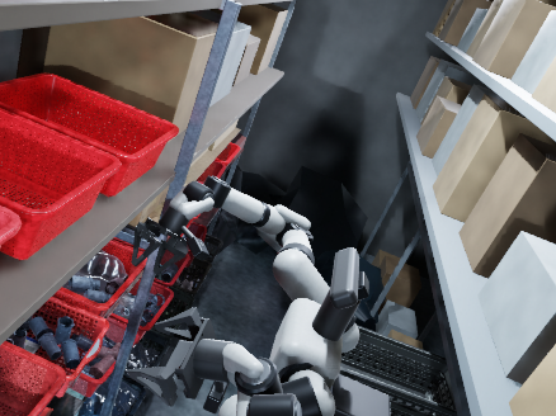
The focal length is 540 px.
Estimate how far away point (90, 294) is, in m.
1.290
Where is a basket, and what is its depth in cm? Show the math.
Pixel: (41, 97)
Edge pixels: (29, 76), (150, 168)
Apparent size = √((150 - 29)² + (168 - 76)²) = 152 px
Actual size ≈ 34.0 cm
Distance from the camera = focal length × actual size / apparent size = 540 × 34.0 / 152 = 120.8 cm
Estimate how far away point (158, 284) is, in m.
2.081
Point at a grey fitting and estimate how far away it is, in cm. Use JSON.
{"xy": [70, 362], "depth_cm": 120.3}
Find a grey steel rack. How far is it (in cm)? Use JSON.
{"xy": [218, 51], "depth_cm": 115.2}
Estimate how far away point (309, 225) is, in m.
1.402
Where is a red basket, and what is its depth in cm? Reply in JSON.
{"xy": [57, 377], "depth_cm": 103.0}
